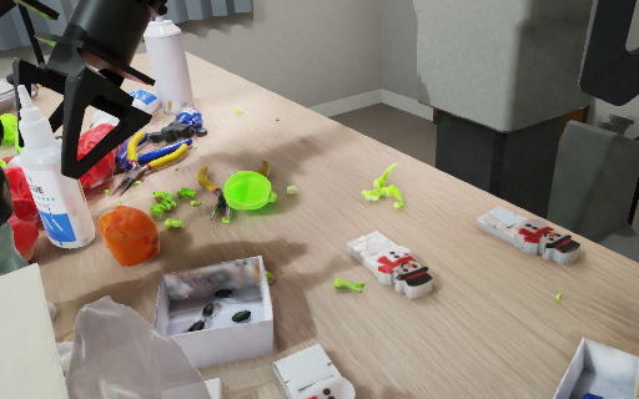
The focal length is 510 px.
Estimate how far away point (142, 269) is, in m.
0.413
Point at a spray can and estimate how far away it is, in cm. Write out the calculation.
Position in the image: (171, 77)
Opposite edges: (152, 72), (187, 66)
Size in pixels = √((187 − 152)² + (72 − 66)²) = 36 px
Real size ≈ 5.2 cm
Depth = focal length × real size / size in pixels = 510 × 5.2 / 36 = 73.7 cm
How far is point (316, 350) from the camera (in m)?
0.308
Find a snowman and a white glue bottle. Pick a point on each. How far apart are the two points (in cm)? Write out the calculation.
Snowman: pixel (518, 232), depth ≈ 39.9 cm
White glue bottle: pixel (43, 178), depth ≈ 41.4 cm
Offset in the image plane ≈ 38.4 cm
Depth offset = 41.4 − 39.9 = 1.5 cm
Distance = √(offset in the image plane² + depth offset²) = √(38.4² + 1.5²) = 38.4 cm
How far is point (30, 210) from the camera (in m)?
0.466
